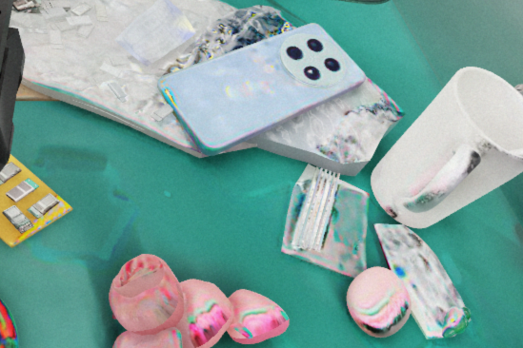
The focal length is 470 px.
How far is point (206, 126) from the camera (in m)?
0.329
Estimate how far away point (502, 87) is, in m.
0.349
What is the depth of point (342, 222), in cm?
36.7
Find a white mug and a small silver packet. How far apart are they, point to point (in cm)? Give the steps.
White mug: at (455, 133), depth ~ 31.3 cm
Small silver packet: at (431, 282), depth ~ 37.1 cm
Difference in the image plane ~ 10.7 cm
Depth difference = 37.1 - 31.3 = 5.8 cm
Total distance = sqrt(difference in the image plane**2 + depth difference**2) = sqrt(10.7**2 + 5.8**2) = 12.2 cm
